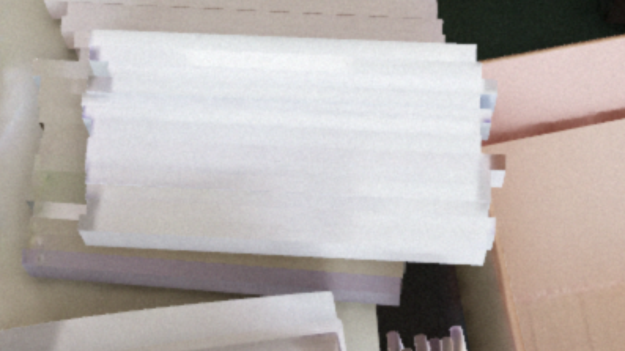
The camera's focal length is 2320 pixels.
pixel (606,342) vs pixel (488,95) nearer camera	pixel (488,95)
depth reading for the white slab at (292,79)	186 cm
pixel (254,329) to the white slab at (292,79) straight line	20 cm
